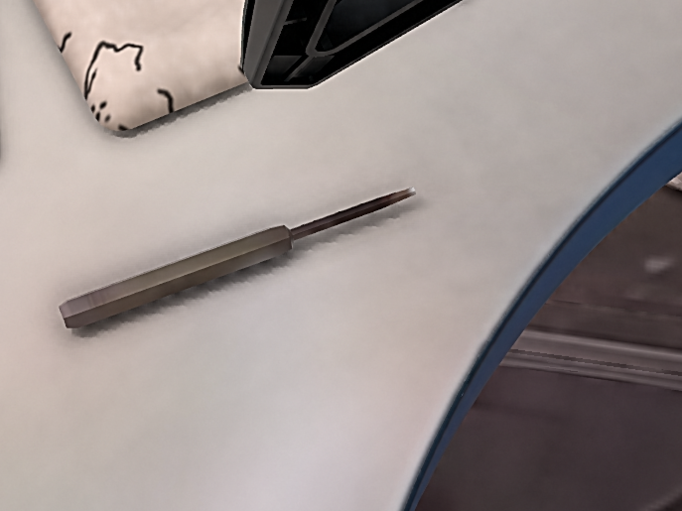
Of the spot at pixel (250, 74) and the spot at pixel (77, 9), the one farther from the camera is the spot at pixel (77, 9).
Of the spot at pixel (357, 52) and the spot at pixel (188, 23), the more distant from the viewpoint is the spot at pixel (188, 23).
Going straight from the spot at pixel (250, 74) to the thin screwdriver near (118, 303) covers 8.9 cm.
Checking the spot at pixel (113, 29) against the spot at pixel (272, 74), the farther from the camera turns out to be the spot at pixel (113, 29).
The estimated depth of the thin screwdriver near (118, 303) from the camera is 31.3 cm.
